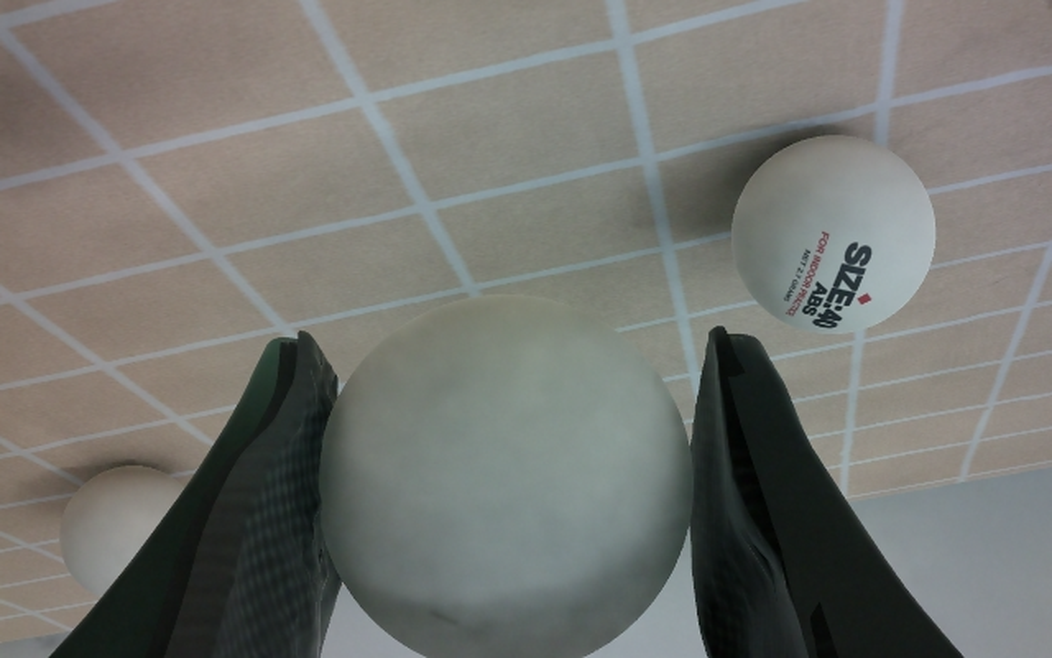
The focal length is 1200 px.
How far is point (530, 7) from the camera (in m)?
0.201
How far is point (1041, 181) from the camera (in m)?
0.276
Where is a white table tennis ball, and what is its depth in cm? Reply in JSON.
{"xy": [505, 446], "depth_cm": 11.0}
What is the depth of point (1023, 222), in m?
0.292
